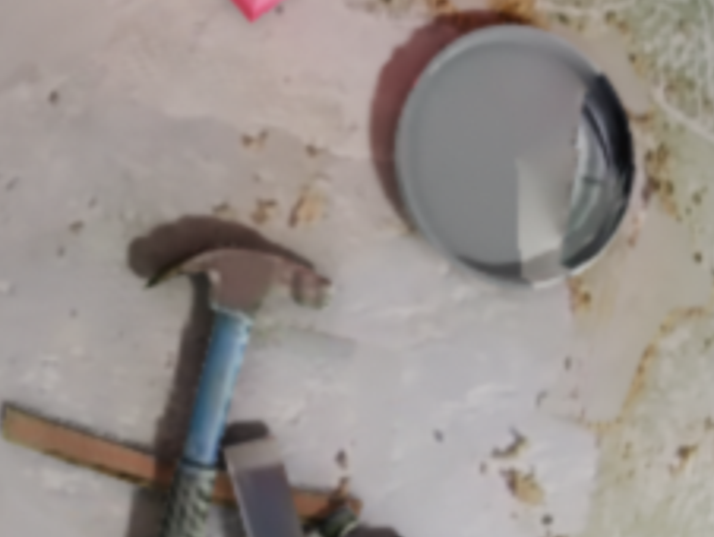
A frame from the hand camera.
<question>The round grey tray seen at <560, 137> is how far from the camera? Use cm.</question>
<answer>42.1 centimetres</answer>
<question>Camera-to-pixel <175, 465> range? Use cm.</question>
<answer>37.5 centimetres</answer>
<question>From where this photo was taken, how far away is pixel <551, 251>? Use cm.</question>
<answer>42.4 centimetres</answer>
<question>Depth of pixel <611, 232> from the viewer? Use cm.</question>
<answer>41.5 centimetres</answer>
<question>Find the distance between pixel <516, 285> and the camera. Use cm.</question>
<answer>40.0 centimetres</answer>
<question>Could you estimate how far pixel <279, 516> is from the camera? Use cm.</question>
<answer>37.3 centimetres</answer>
